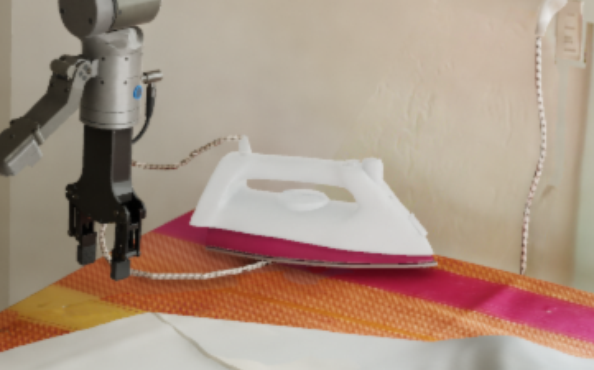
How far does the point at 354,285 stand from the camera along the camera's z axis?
3146 millimetres

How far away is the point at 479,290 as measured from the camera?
3146 mm

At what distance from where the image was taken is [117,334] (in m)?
3.00

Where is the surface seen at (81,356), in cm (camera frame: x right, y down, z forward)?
(-19.9, 15.8, 294.5)

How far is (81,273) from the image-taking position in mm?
3148

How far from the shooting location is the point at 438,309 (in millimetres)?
3093

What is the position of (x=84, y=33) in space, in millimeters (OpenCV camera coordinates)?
(-194, -139, 2919)

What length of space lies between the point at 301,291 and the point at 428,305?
0.414 ft

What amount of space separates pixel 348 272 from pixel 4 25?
55.9 centimetres

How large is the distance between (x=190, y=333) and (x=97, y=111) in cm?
23.2

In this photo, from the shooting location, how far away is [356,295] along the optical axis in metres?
3.12

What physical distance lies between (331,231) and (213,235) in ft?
0.41

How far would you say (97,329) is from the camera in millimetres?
3009

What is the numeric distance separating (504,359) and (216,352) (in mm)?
269

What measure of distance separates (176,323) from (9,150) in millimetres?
255

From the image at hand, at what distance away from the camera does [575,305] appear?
311.9 cm

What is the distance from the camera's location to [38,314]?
3.04 meters

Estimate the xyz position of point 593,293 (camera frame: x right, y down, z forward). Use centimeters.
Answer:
(29.4, 10.8, 315.1)
